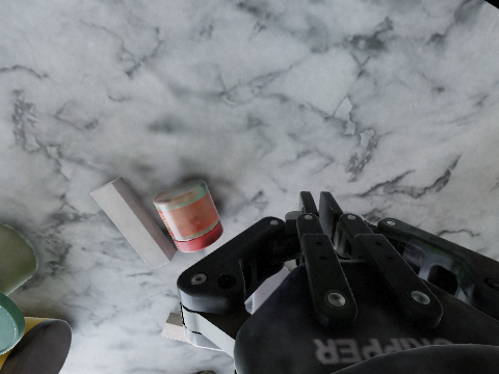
Work out how much the end effector should move sideways and vertically to point at the red lid jar at (189, 217).
1) right: 4 inches, down: 1 inch
2) left: 4 inches, up: 1 inch
3) right: 4 inches, up: 1 inch
4) left: 4 inches, down: 1 inch
=> 4)
For alignment with the light grey rectangular block at (142, 232), is a left correction of the hand required?
1) No
2) Yes
=> 2)
How far forward along the gripper's axis does the light grey rectangular block at (142, 232) sit relative to the gripper's fingertips?
1) 3 inches
2) 2 inches
=> 2)
Quick check: fingertips to pixel (404, 163), along the approach axis, how far?
1) 5 inches
2) 8 inches
3) 4 inches
4) 3 inches
=> 4)
How far is pixel (201, 226) from the end effector fingertips?
1) 2 inches
2) 4 inches
=> 2)
Distance of the red lid jar at (189, 217) from the lens?
1) 8 inches
2) 4 inches
=> 1)
Teleop check — nudging the hand 1 inch forward, would it still be short of pixel (391, 150)?
1) Yes
2) No
=> 1)
